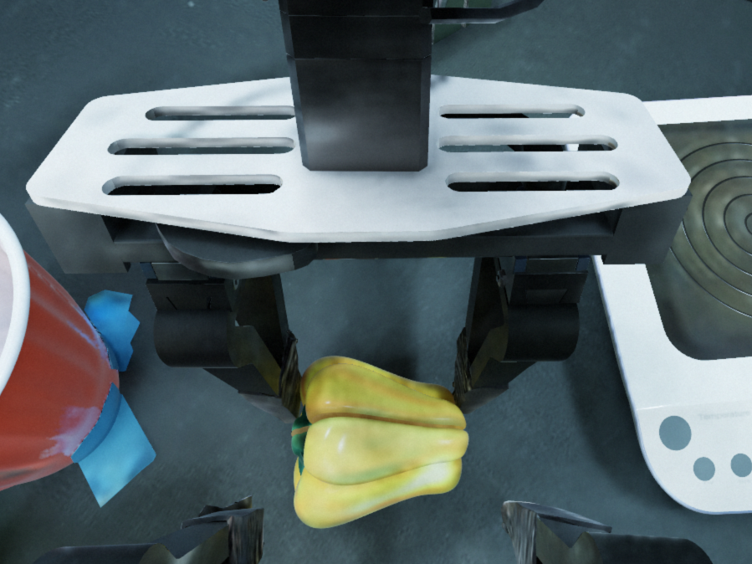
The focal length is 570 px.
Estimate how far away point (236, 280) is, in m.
0.151
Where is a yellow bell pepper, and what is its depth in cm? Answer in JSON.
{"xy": [331, 475], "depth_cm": 17.2}
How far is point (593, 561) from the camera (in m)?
0.101
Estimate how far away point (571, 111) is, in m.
0.155
